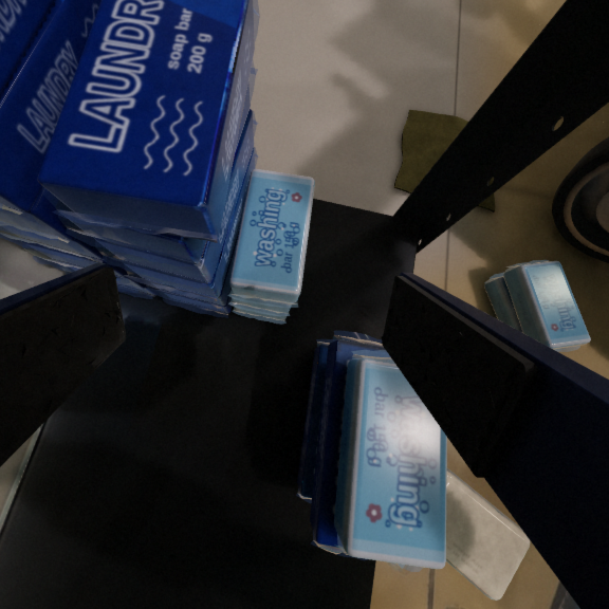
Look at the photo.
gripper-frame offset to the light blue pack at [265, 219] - Right by 0.1 cm / up by 1.6 cm / forward by 12.8 cm.
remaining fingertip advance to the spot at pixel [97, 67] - 5.4 cm.
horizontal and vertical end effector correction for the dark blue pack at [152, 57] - Left by 4.2 cm / up by 8.6 cm.
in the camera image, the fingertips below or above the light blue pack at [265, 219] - Below.
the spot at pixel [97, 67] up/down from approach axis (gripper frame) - Up by 8.1 cm.
